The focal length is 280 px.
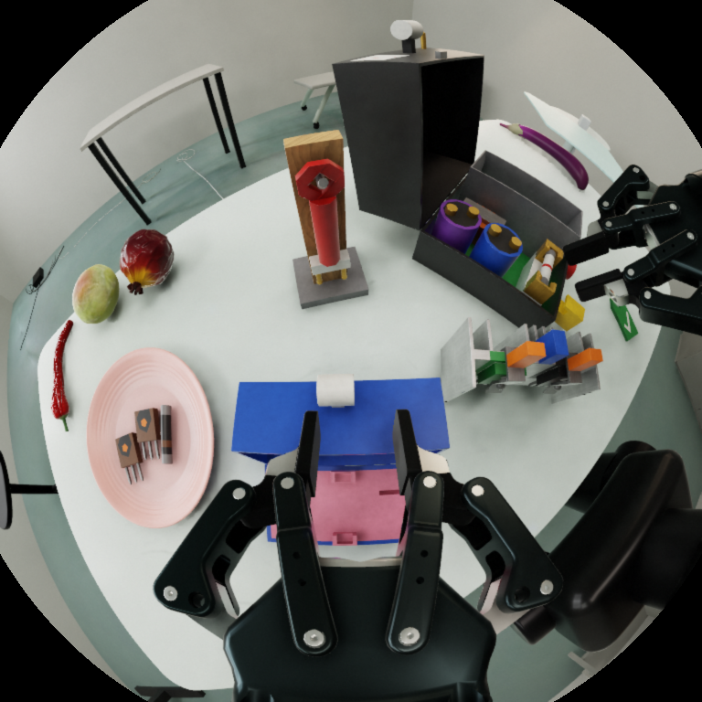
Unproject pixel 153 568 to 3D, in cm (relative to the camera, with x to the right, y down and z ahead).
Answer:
(-22.5, 24.7, 19.1)

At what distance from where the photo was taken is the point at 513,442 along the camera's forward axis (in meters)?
0.241

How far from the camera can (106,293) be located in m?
0.257

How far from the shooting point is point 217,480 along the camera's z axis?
23.2cm

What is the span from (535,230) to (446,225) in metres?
0.133

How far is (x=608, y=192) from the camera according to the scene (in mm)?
120

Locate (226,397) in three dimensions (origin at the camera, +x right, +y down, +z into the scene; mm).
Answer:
(-125, 46, 259)

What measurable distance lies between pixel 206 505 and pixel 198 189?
1.879 meters

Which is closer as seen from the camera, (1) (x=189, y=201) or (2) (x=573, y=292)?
(2) (x=573, y=292)

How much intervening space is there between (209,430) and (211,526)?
16.9 centimetres

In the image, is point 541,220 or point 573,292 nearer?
point 541,220

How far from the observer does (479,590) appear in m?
0.725

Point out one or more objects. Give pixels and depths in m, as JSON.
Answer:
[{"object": "dark grey box", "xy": [436, 128], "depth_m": 0.287}, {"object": "side table", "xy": [203, 72], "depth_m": 0.778}]

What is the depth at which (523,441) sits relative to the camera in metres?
0.241

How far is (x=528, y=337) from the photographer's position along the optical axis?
0.642ft

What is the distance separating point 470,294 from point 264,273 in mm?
238

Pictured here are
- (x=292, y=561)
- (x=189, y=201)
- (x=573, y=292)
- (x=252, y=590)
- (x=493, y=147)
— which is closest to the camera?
(x=292, y=561)

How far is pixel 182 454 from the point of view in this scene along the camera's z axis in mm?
235
